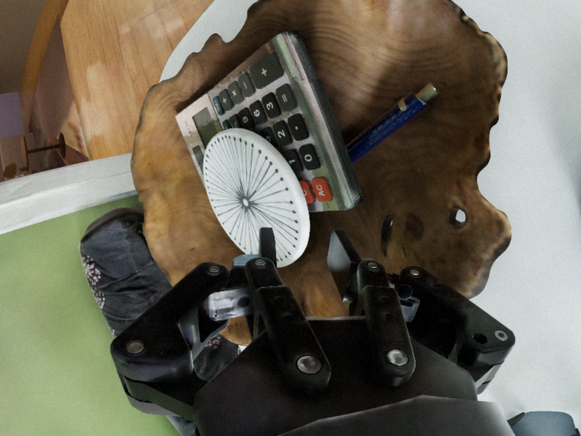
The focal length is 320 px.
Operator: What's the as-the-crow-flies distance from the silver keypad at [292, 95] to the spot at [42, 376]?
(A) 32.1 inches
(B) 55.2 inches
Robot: A
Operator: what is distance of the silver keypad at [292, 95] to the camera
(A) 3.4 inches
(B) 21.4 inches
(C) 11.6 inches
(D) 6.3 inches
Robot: D
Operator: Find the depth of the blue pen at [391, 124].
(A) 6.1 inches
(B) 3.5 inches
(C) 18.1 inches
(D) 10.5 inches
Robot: A
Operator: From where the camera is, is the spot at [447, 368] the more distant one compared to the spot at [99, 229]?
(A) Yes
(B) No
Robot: B
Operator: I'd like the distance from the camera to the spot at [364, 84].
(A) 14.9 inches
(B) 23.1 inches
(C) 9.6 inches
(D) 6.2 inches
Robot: D
